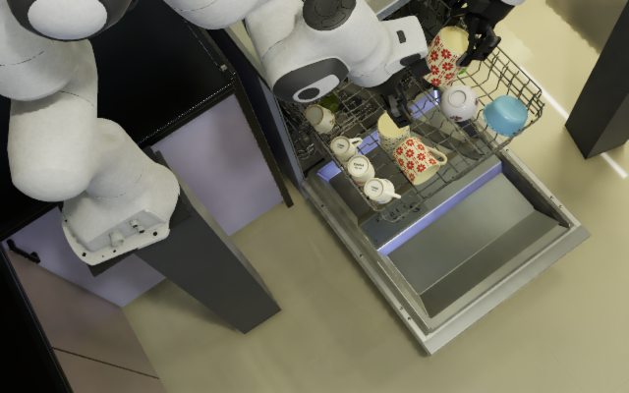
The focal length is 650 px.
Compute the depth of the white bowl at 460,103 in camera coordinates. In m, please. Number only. 1.64
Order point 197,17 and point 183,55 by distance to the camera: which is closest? point 197,17
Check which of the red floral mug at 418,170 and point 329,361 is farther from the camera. point 329,361
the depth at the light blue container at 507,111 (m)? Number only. 1.60
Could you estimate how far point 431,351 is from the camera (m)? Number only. 1.83
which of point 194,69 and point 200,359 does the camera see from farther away point 200,359
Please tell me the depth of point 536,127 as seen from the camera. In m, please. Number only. 2.20
